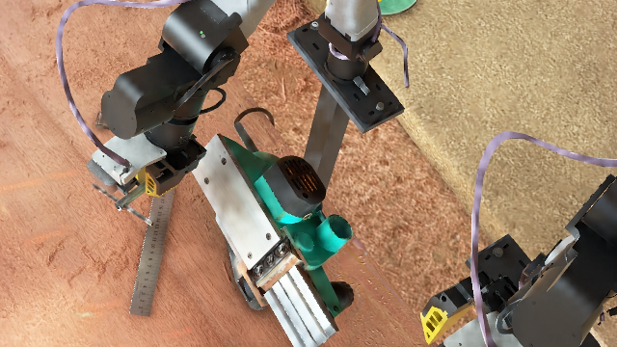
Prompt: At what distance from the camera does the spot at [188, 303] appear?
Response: ~1.20 m

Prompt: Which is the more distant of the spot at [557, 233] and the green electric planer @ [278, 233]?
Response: The spot at [557, 233]

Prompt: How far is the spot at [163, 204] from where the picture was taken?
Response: ~1.27 m

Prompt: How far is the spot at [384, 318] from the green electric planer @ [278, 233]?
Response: ~0.20 m

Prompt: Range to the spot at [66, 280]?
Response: ~1.19 m

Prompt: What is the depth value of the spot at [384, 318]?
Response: ~1.23 m

